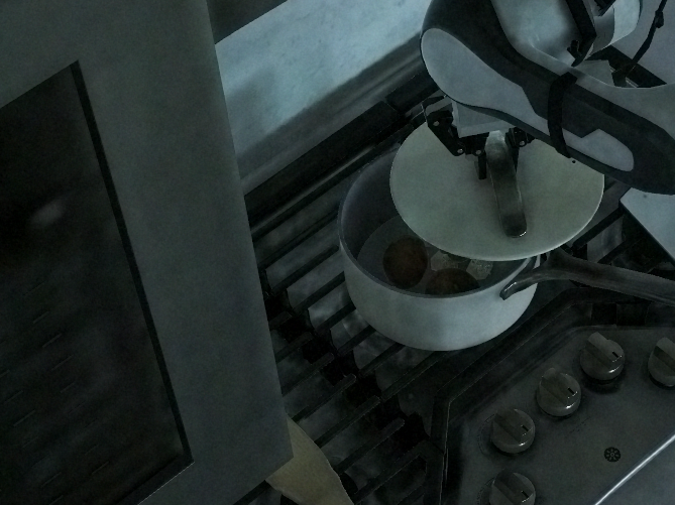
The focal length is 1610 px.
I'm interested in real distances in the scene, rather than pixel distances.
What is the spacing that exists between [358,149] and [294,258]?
0.508ft

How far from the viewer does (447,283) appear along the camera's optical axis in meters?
1.586

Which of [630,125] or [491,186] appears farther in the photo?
[491,186]

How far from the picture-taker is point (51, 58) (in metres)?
0.659

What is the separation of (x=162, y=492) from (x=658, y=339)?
32.79 inches

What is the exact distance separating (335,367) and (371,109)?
1.114 feet

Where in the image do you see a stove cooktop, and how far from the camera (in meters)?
(490,358), 1.601 meters

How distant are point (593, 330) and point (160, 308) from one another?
90.4cm

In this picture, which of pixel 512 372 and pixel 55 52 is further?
pixel 512 372

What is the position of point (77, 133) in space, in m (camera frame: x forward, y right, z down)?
(0.702, -0.114, -0.052)

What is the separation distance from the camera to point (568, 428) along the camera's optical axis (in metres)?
1.583

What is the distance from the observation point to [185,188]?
30.35 inches

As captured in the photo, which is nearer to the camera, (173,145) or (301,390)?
(173,145)

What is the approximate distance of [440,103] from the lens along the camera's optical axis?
1443mm

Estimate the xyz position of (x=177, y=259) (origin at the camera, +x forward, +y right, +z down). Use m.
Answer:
(0.800, -0.080, 0.004)

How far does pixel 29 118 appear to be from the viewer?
2.220 ft

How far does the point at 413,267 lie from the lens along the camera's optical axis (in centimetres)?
161.5

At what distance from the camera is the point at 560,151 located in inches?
46.16
